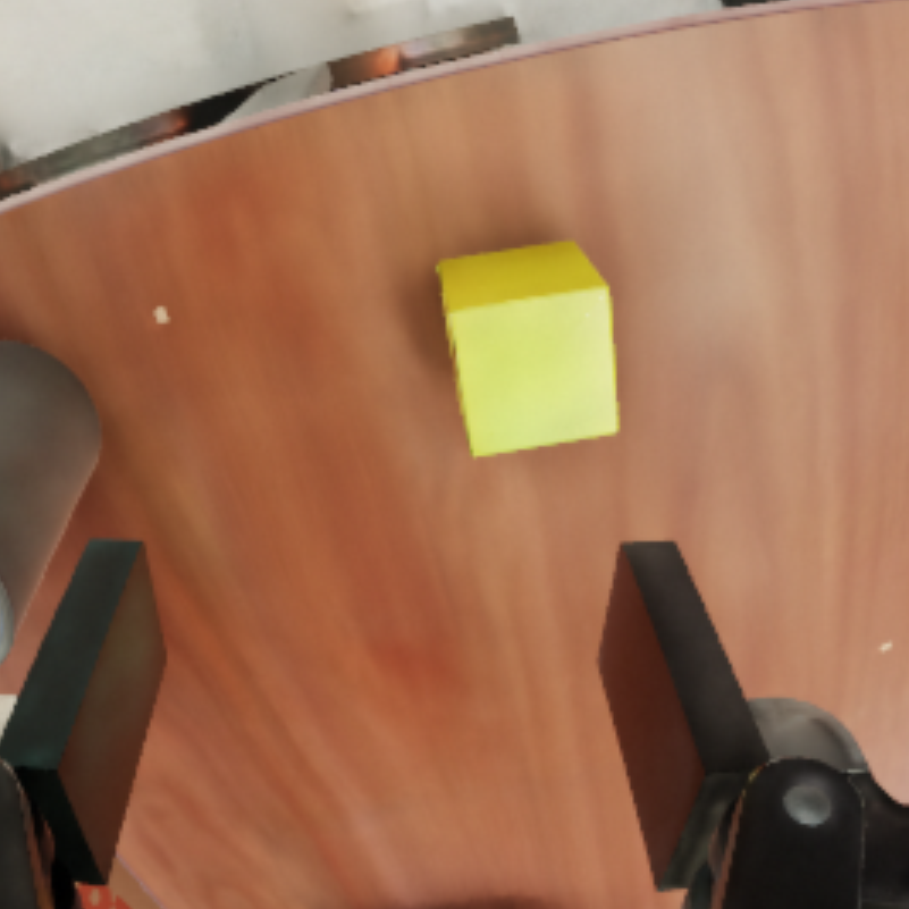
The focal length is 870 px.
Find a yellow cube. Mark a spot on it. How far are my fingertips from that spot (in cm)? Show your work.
Where the fingertips would meet: at (382, 579), depth ≈ 11.3 cm
Yellow cube: at (529, 359), depth ≈ 15.3 cm
Ahead = object depth − fingertip depth = 15.3 − 11.3 = 4.0 cm
Right of the fingertips ≈ 2.6 cm
Down from the fingertips ≈ -3.2 cm
Distance = √(ahead² + right² + down²) = √(4.0² + 2.6² + (-3.2)²) = 5.7 cm
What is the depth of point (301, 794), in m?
0.255
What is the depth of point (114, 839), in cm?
8.5
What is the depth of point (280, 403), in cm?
18.9
